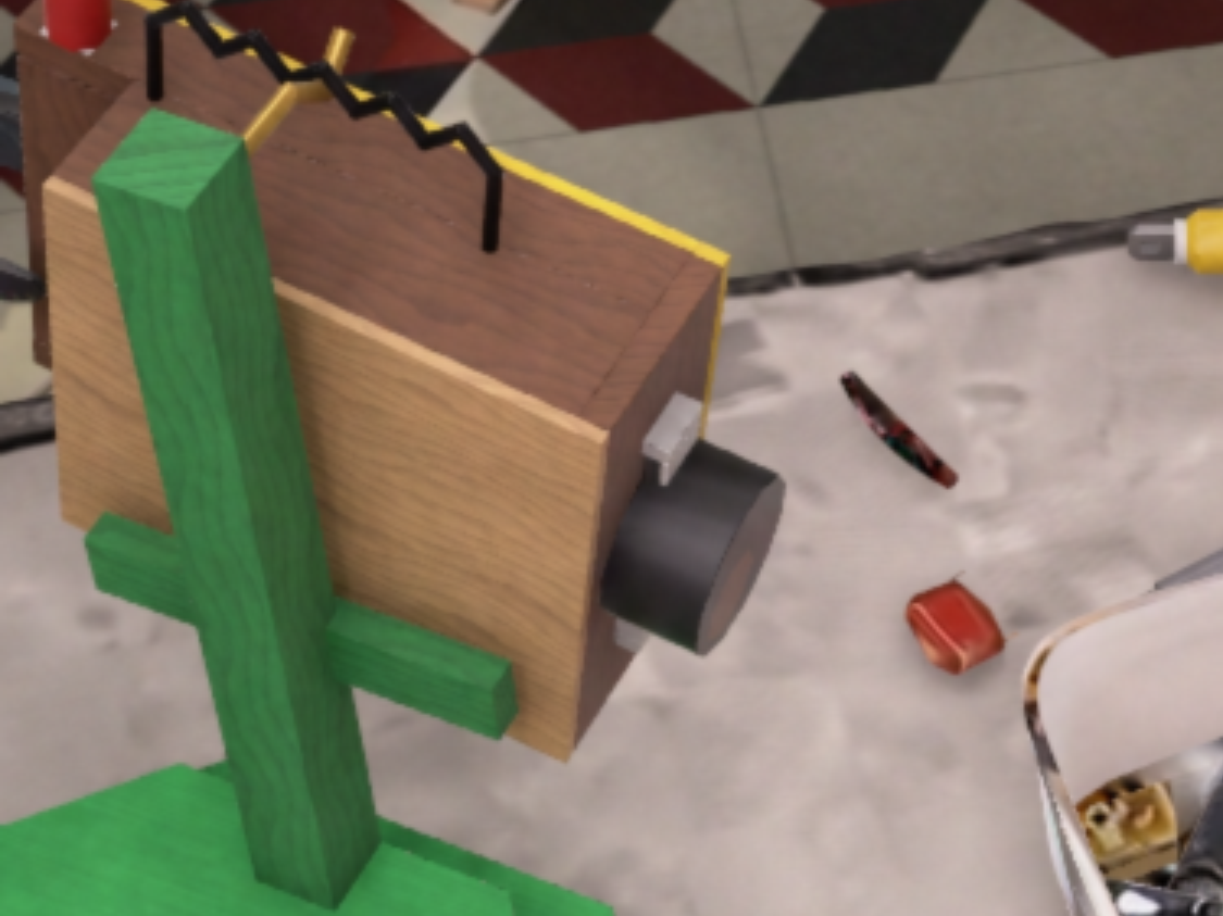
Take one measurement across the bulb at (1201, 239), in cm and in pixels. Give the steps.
True size ≈ 2.0 cm
Edges: (1201, 208), (1201, 273)
Size in pixels = 273 - 208 = 65 px
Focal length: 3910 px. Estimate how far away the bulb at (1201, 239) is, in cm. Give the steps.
Distance = focal length * true size / size in pixels = 3910 * 2.0 / 65 = 120.3 cm
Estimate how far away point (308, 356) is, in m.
0.90
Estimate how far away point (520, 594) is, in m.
0.92
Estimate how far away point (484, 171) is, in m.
0.88
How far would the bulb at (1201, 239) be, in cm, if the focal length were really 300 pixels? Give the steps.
Distance = focal length * true size / size in pixels = 300 * 2.0 / 65 = 9.2 cm
